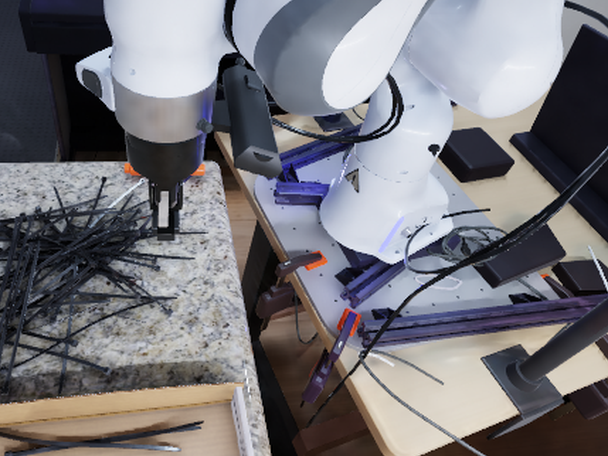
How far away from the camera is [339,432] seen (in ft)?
4.14

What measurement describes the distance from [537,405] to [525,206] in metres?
0.43

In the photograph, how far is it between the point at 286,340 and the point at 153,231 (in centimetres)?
119.3

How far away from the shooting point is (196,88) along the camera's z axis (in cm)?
36.0

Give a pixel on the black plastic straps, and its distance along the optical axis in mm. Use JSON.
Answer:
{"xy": [98, 262], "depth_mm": 592}

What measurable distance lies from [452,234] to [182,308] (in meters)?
0.49

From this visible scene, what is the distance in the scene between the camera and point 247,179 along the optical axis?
2.974 ft

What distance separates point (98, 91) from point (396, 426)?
0.55 m

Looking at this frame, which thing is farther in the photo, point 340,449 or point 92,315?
point 340,449

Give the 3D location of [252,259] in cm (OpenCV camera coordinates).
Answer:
(-13.6, 8.0, 120.3)

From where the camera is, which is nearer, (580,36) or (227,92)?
(227,92)

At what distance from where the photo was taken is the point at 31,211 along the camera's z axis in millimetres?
640

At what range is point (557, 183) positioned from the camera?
3.585ft

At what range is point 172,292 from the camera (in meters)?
0.61

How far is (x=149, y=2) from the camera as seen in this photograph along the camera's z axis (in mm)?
295

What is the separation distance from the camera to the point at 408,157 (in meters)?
0.66

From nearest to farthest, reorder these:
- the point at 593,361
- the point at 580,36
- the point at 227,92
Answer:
the point at 227,92, the point at 593,361, the point at 580,36

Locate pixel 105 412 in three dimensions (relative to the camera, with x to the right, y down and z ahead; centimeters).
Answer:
(-21.3, 19.8, 48.6)
